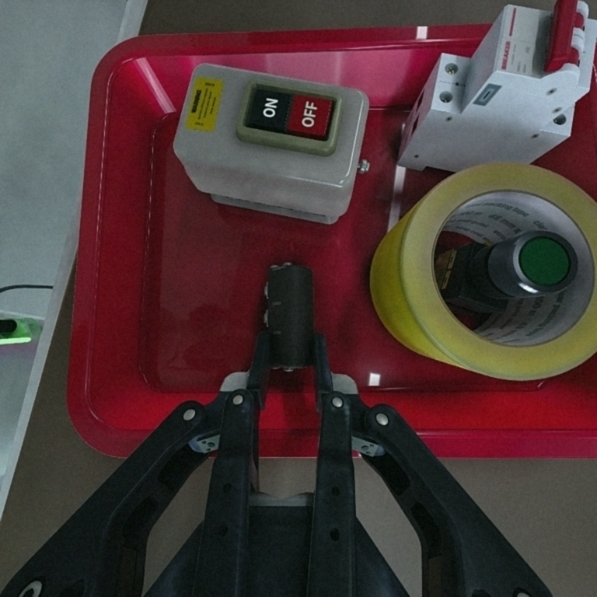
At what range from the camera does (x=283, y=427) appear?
12.5 cm

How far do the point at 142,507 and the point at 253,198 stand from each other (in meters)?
0.16

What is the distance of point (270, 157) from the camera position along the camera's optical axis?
0.377 ft

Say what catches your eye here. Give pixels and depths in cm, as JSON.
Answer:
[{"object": "black terminal block", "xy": [289, 297], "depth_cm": 12.7}, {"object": "white circuit breaker", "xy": [508, 104], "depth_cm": 11.1}, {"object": "grey switch box", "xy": [284, 155], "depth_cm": 11.5}]

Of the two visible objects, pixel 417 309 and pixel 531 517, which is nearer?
pixel 417 309

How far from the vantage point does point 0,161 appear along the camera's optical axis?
1.666ft

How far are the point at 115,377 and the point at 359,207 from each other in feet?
0.67

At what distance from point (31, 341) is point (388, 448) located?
364 millimetres

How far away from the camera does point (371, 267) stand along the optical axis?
157 millimetres

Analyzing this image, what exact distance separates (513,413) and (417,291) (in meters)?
0.10

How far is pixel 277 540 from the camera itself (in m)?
0.06

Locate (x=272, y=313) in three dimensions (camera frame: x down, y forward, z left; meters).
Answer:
(0.009, 0.130, 0.015)

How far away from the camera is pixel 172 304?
162 millimetres

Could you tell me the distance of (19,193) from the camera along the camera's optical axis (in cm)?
54.9

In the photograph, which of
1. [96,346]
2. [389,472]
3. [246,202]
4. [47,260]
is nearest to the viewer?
[389,472]

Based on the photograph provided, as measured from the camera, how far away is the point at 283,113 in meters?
0.11

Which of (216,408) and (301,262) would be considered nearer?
(216,408)

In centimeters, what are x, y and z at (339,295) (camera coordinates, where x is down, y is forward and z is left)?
(-0.3, 16.0, -3.0)
